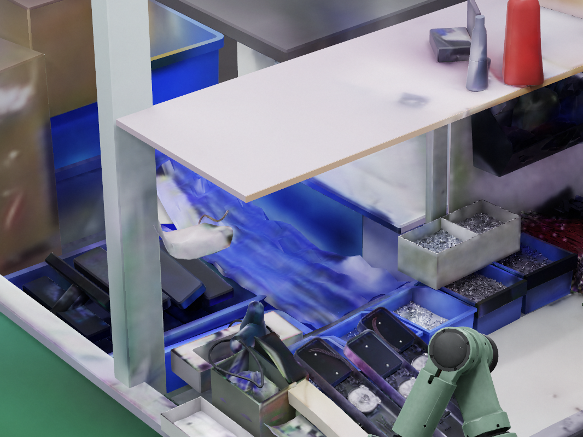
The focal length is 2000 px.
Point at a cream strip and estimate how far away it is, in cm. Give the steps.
Pixel: (339, 425)
Edges: (316, 426), (336, 404)
Apparent size = √((336 - 316)² + (426 - 404)²) = 30 px
Real size ≈ 4.4 cm
Distance = focal length × real size / apparent size = 2000 × 4.4 / 30 = 293.3 cm
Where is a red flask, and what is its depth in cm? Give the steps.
Pixel: (518, 38)
Edges: (504, 42), (540, 42)
Apparent size = 540 - 504 = 36 px
Real size ≈ 5.3 cm
Distance = focal length × real size / apparent size = 2000 × 5.3 / 36 = 294.4 cm
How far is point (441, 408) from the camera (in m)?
2.368
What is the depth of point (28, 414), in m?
3.056
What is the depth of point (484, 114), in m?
3.244
